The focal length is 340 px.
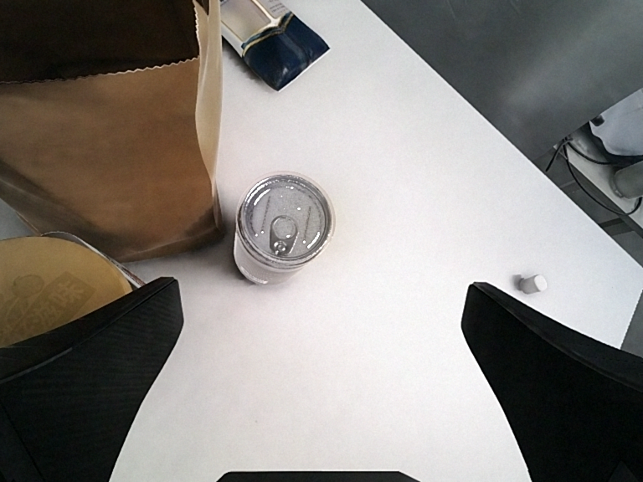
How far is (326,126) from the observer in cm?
41.8

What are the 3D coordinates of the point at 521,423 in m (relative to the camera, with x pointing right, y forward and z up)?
(0.055, 0.094, -0.050)

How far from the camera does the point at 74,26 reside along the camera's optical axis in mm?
307

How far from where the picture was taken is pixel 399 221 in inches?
16.19

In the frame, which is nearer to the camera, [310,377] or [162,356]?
[162,356]

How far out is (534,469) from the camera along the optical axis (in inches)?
3.45

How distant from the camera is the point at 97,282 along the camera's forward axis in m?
0.174

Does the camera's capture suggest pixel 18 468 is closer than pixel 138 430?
Yes

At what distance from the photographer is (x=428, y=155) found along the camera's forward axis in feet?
1.469

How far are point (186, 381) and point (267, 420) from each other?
0.274 ft

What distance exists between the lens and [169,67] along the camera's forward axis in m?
0.101

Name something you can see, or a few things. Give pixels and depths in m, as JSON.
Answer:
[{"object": "small white cylinder", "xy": [537, 284], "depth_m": 0.413}, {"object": "can", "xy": [276, 242], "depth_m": 0.240}]

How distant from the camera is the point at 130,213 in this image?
0.615ft

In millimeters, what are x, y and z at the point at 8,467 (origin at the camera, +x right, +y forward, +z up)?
(-55, 60, -40)

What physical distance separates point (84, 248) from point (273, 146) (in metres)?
0.253

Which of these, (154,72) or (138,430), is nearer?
(154,72)

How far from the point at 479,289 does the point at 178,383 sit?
0.286 metres
